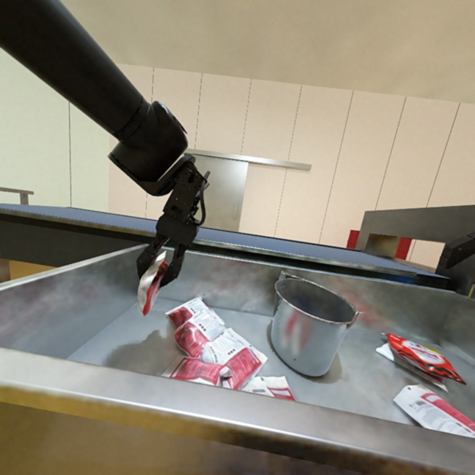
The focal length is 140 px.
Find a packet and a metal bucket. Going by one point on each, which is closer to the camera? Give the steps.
Packet: pixel (148, 292), depth ≈ 27.9 cm
Metal bucket: pixel (310, 331), depth ≈ 37.0 cm
Comparison: 27.9 < 37.0
Answer: packet
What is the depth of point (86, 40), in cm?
15.3
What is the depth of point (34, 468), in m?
0.151
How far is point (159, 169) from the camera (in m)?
0.262
